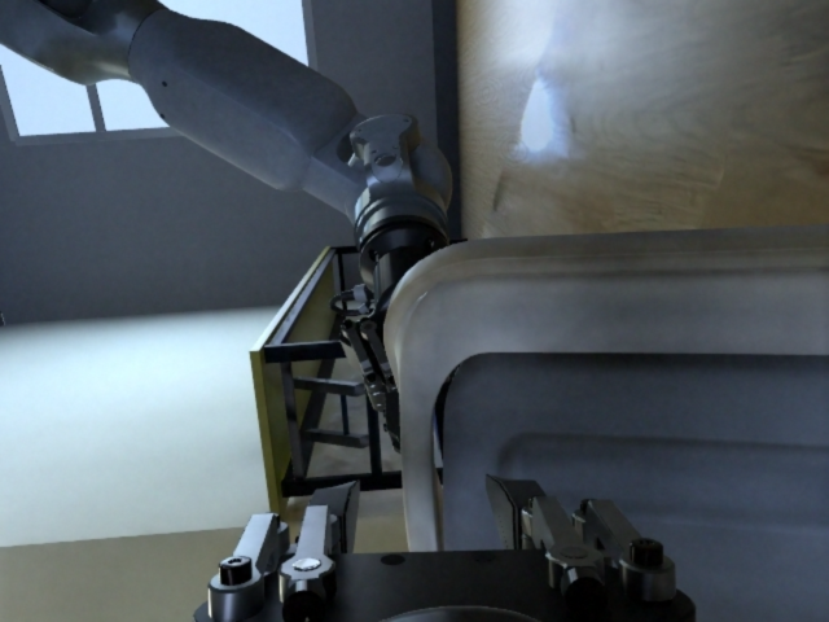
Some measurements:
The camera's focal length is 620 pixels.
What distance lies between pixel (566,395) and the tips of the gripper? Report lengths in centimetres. About 6.7 cm.
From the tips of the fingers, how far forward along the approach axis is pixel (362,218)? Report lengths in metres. About 0.240 m.
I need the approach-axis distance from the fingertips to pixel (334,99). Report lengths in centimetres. About 30.6 cm.
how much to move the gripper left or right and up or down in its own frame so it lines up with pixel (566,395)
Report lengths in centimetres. Right by 5.8 cm, then up by 3.1 cm.
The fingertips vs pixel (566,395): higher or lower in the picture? Lower.
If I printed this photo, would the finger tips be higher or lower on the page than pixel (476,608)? Higher.
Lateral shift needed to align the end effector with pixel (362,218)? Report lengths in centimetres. Left by 3.7 cm.
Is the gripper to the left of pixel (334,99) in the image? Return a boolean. False
